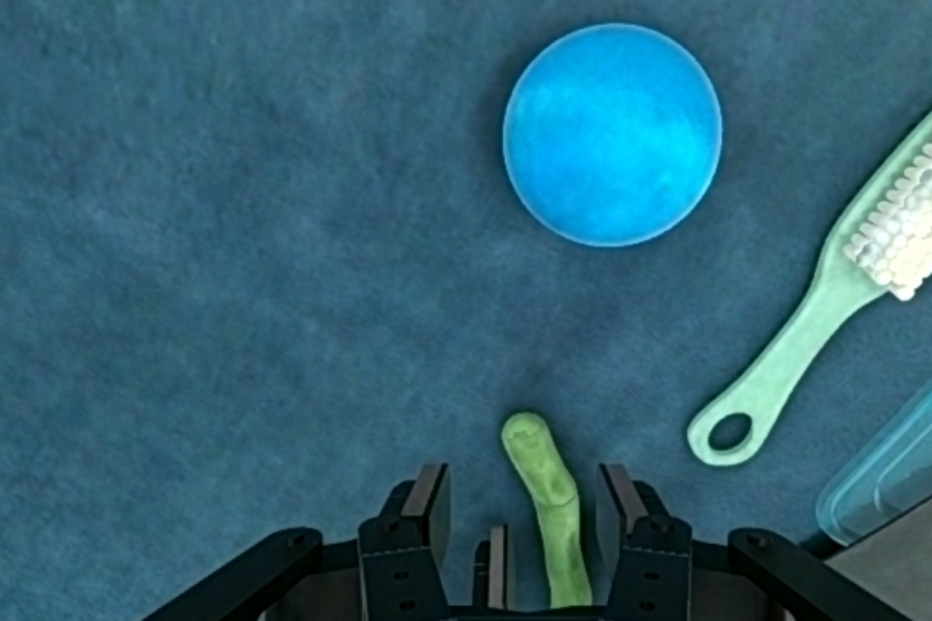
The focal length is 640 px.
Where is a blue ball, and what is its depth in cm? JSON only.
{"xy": [610, 121], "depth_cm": 15.7}
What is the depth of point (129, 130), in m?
0.217
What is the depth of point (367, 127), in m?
0.217
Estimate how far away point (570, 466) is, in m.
0.265
